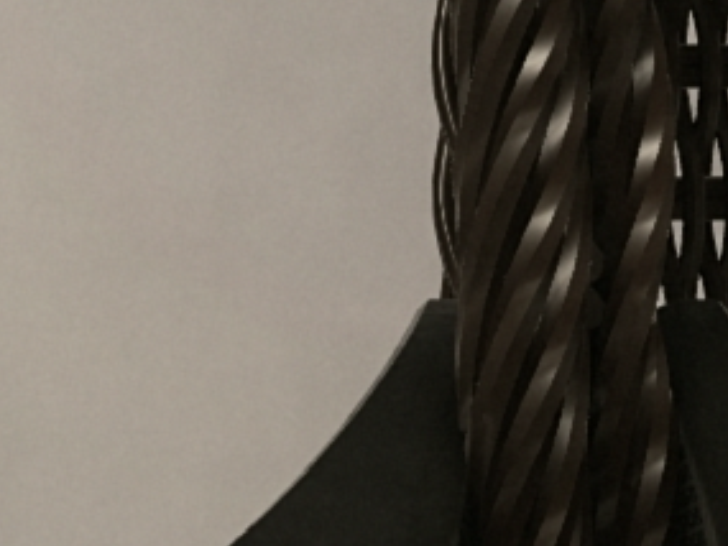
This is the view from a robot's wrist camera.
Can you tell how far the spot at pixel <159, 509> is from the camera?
I'd say 0.399m.
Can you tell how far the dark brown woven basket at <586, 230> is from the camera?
I'd say 0.098m.
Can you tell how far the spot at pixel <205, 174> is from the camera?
I'd say 0.393m.
